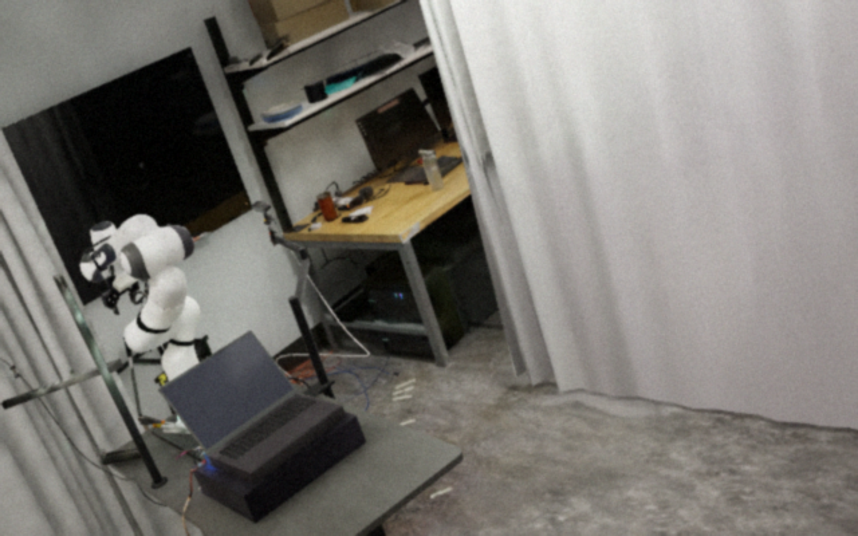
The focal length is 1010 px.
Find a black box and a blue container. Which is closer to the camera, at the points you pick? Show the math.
Black box: at (288, 477), depth ≈ 276.5 cm
Blue container: at (271, 115), depth ≈ 520.3 cm
Comparison: 276.5 < 520.3
Answer: black box
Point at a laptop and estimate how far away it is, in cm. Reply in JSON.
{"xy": [232, 434], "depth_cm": 290.6}
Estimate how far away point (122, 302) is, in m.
4.975
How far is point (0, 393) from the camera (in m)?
3.248
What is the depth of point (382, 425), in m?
2.988
